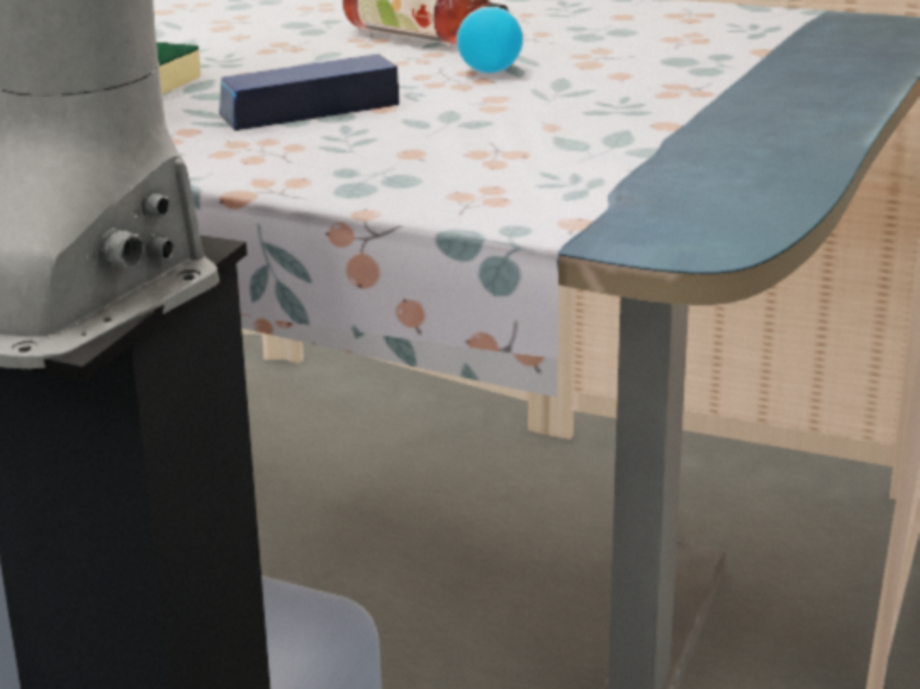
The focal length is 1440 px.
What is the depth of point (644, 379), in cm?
141.0
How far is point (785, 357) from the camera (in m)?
1.944
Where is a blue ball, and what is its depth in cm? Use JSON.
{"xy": [484, 51], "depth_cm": 135.6}
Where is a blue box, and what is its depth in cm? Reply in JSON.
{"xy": [379, 85], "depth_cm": 130.0}
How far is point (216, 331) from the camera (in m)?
1.023
